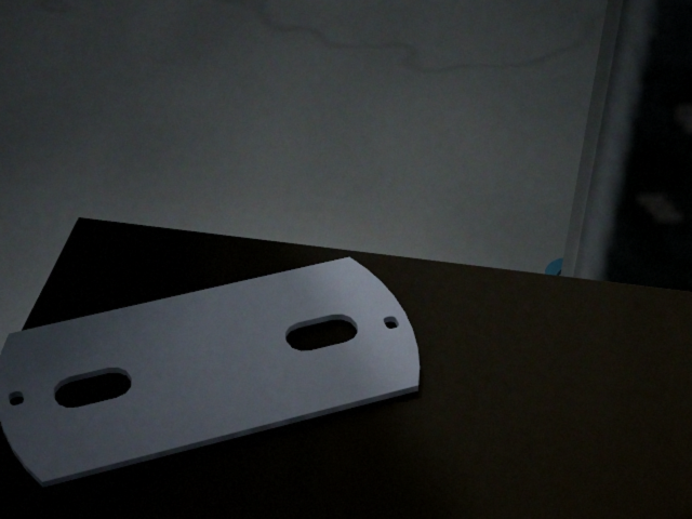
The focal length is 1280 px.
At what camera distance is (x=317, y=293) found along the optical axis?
0.29m

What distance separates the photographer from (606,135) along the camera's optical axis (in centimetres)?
55.9

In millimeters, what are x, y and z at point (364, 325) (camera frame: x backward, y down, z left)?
(-280, 15, -4)

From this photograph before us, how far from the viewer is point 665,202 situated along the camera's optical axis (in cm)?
57.0

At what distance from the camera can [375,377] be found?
0.27 meters

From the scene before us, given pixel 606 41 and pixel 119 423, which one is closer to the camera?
pixel 119 423

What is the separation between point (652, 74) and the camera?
528mm

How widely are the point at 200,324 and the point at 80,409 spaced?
33 millimetres

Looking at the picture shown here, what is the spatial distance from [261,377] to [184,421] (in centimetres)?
1.9

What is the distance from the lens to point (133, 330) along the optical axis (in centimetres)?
27.8

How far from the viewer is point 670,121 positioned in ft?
1.78

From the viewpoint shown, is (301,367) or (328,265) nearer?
(301,367)

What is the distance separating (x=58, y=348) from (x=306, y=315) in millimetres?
54

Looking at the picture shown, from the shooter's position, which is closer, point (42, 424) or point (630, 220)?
point (42, 424)

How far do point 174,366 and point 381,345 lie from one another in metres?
0.04

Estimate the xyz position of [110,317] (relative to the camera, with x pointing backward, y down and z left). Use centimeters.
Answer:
(-28.1, 1.3, 5.1)

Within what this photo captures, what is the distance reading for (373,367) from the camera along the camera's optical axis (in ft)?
0.89
